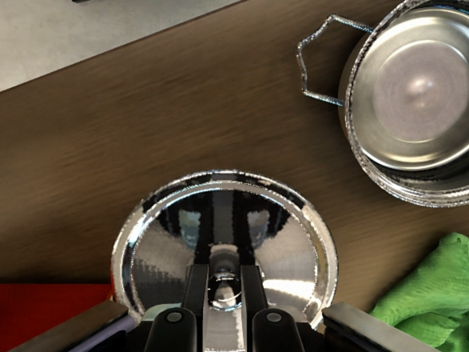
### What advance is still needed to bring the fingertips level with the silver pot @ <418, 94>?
1.5 inches

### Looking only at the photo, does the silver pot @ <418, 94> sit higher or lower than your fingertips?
higher

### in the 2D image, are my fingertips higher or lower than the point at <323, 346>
higher

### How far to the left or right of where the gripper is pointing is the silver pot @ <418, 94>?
3.9 inches to the right

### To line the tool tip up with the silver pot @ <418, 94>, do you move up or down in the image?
up

